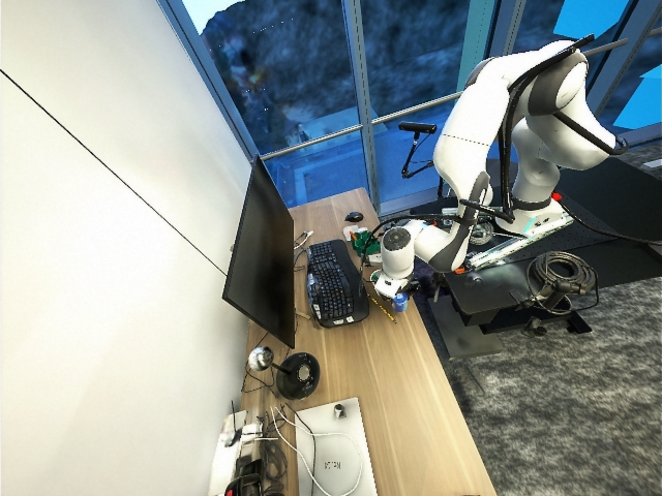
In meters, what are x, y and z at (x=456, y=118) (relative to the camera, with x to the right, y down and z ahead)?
(0.267, -0.276, 0.480)

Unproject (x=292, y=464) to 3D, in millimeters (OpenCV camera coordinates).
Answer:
(-121, 673, 701)

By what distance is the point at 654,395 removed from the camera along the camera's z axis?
1.108 metres

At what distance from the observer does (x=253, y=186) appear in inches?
33.49

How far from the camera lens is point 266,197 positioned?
0.950 meters

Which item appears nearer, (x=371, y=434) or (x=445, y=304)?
(x=371, y=434)

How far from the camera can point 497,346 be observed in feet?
4.291

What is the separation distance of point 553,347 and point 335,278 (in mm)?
1381

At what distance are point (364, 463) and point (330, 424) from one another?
0.445 ft

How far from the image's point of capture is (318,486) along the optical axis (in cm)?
64.4

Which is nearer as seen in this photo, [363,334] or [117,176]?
[117,176]

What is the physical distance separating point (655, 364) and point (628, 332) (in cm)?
16.6

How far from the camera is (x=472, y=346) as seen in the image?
1.337 metres

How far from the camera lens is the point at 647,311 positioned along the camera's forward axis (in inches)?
51.93

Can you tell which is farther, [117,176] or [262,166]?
[262,166]

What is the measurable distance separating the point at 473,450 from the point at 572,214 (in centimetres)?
86.8

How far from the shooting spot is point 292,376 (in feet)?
2.489
